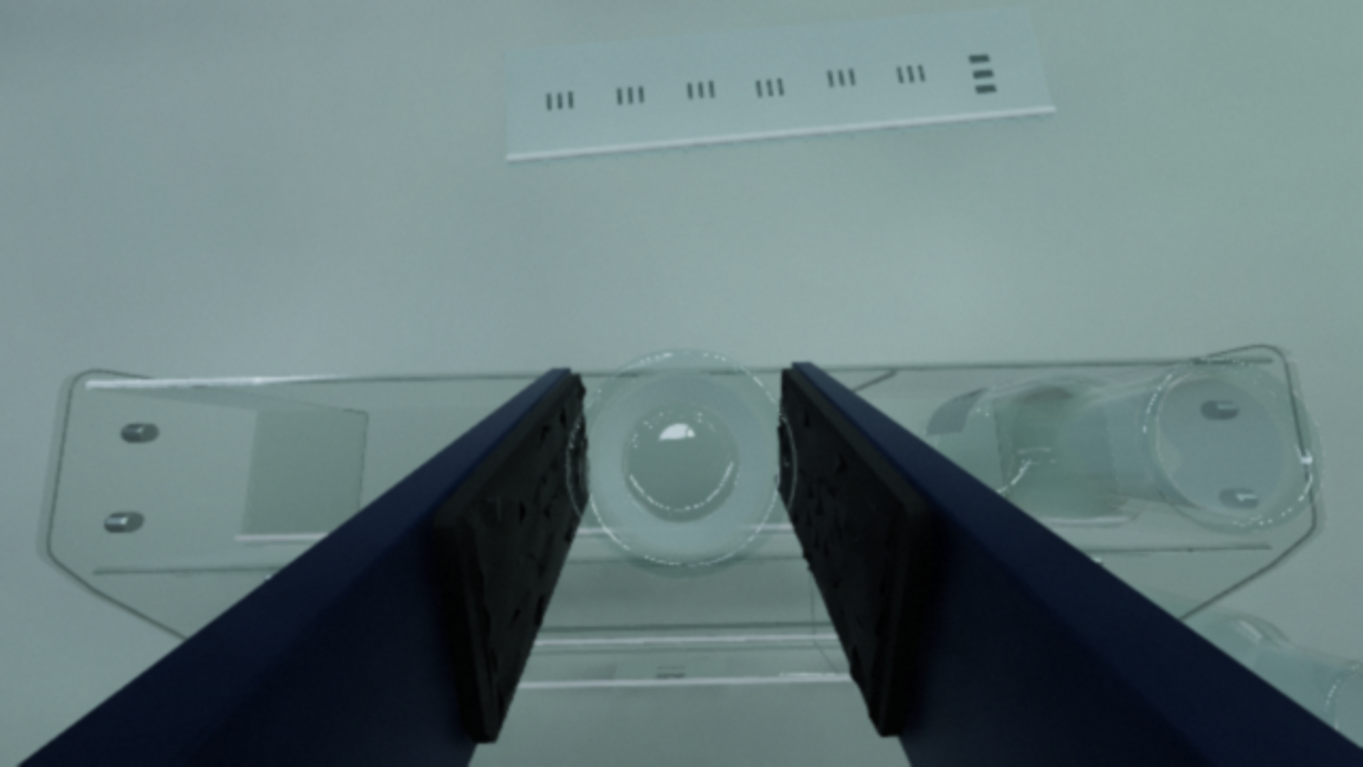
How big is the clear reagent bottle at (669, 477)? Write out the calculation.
True span ≈ 3.5 cm
Edges: (602, 545), (764, 383)
Span in the image = √((764 - 602)² + (545 - 383)²) = 229 px
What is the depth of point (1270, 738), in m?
0.019
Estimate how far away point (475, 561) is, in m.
0.041
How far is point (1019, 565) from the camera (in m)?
0.030
